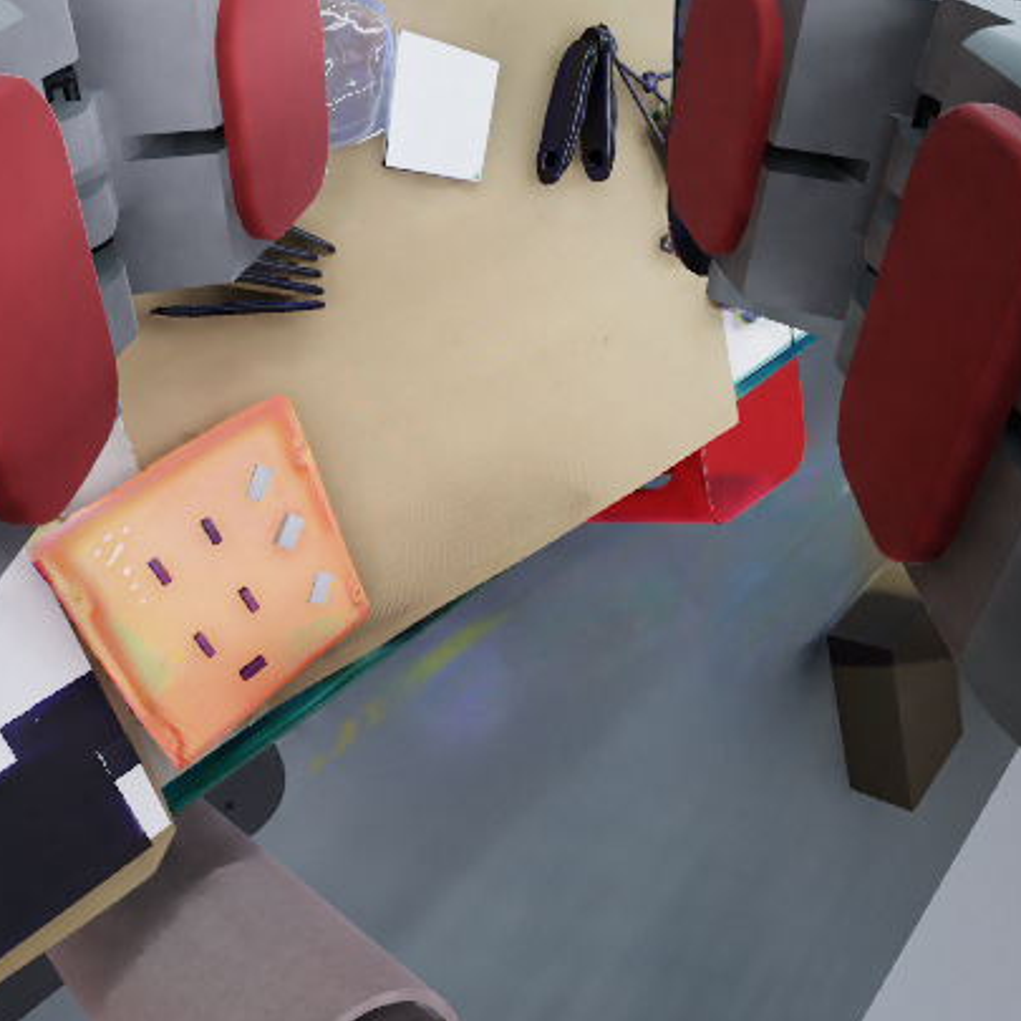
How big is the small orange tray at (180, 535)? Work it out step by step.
Actual span ~ 14.7 cm
Edge pixels: (100, 660), (329, 501)
Apparent span = sqrt((329 - 100)**2 + (660 - 501)**2) = 279 px
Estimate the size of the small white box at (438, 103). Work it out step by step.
Actual span ~ 8.3 cm
Edge pixels: (427, 173), (448, 45)
Apparent span = sqrt((448 - 427)**2 + (173 - 45)**2) = 130 px
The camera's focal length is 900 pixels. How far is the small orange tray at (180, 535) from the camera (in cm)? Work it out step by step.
Distance from the camera = focal length * actual span / apparent span = 900 * 14.7 / 279 = 47.4 cm
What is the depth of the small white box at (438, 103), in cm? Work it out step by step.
Distance from the camera = focal length * actual span / apparent span = 900 * 8.3 / 130 = 57.5 cm
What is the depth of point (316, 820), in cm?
150.0
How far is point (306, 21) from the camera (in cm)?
11.7
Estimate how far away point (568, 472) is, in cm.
69.3
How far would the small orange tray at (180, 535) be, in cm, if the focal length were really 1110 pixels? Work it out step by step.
Distance from the camera = focal length * actual span / apparent span = 1110 * 14.7 / 279 = 58.5 cm
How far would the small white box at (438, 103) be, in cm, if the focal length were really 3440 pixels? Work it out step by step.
Distance from the camera = focal length * actual span / apparent span = 3440 * 8.3 / 130 = 219.6 cm
